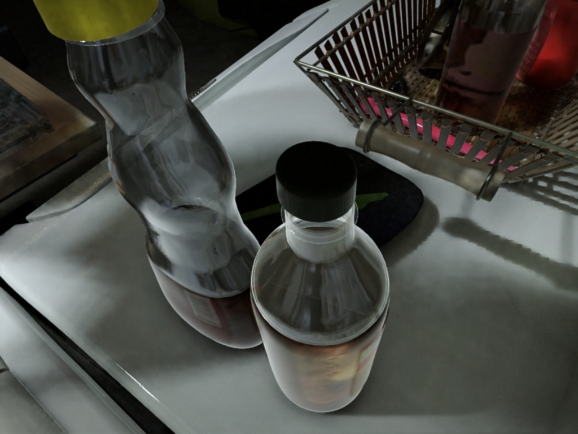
From where the picture was taken, the wire basket at (429, 160) is about 25.2 cm away.
In camera coordinates, pixel (429, 51) has a depth of 51.6 cm.
Along the camera's viewing axis, the clear bottle at (320, 341) is 17.5 cm out.
From pixel (258, 119) to pixel (446, 87) it is 20.2 cm.
The distance between the camera and pixel (96, 299) comes out to 33.2 cm.
Behind pixel (446, 87), at a greater camera distance, sits pixel (101, 174), by 7.3 cm.
Along the camera's viewing axis, pixel (258, 119) is 46.6 cm out.
